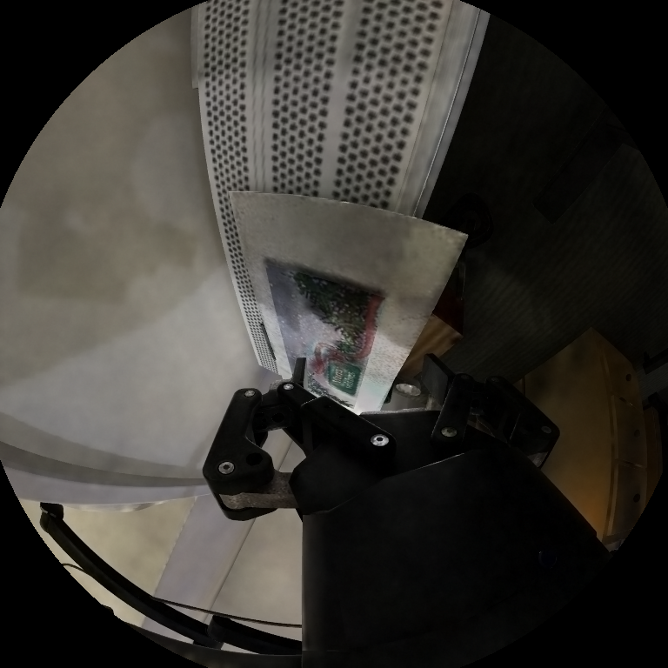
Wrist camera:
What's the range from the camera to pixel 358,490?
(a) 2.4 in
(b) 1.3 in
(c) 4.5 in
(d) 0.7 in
a
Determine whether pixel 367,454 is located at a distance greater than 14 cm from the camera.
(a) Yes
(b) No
b
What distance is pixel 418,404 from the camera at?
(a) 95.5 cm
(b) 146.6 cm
b
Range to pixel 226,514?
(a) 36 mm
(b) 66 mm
b
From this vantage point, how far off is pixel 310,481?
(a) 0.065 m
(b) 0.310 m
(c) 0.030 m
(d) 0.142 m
a
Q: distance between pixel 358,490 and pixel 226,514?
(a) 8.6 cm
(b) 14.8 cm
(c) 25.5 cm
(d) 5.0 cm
d
